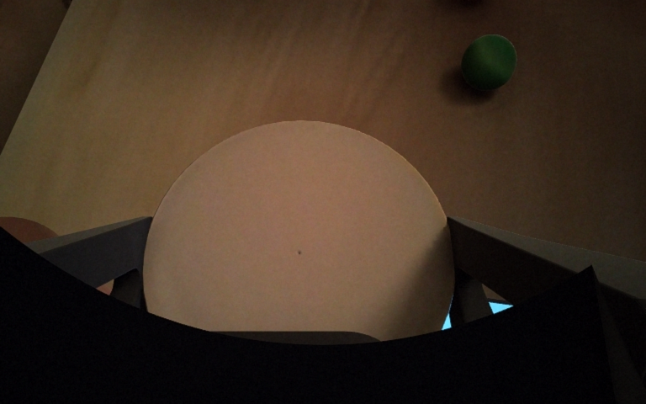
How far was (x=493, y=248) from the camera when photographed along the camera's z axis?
97mm

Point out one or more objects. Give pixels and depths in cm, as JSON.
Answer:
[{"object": "green ball", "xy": [495, 58], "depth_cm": 27.4}]

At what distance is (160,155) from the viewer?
0.279 m

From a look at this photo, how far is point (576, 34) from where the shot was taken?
31.6cm

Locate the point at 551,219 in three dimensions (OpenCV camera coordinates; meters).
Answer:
(0.111, 0.008, 0.265)

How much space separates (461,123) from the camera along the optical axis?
0.948 feet

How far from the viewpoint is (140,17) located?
0.319m

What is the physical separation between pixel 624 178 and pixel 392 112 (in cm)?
12.2

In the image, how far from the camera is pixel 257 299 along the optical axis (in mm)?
119

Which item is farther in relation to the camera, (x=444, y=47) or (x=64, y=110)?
(x=444, y=47)

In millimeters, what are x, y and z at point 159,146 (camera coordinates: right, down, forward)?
(-85, -29, 282)

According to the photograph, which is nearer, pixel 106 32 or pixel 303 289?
pixel 303 289

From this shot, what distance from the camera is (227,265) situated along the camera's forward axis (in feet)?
0.400

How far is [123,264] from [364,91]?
21.0 centimetres

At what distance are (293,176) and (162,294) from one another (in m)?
0.040

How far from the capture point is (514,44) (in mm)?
312

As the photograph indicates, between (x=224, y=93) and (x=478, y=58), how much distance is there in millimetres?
135

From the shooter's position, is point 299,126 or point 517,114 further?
point 517,114
